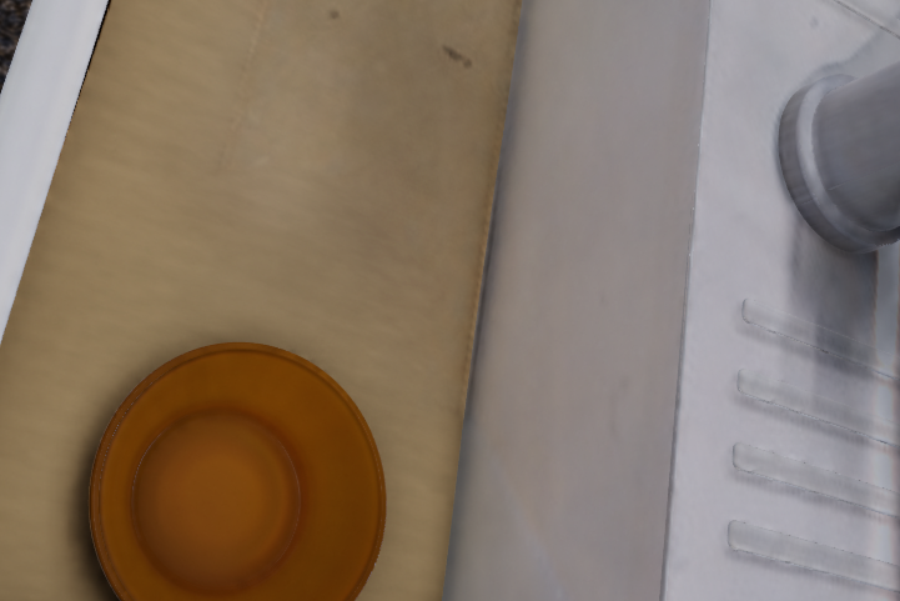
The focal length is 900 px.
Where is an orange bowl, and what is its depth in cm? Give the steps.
Pixel: (202, 550)
Edge pixels: (88, 501), (386, 501)
Span in pixels = 386 − 88 = 298 px
Real span ≈ 7.9 cm
Depth = focal length × real span ÷ span in pixels = 900 × 7.9 ÷ 298 = 23.9 cm
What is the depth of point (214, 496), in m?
0.25
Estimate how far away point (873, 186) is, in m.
0.23
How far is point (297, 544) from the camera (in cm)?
25.5
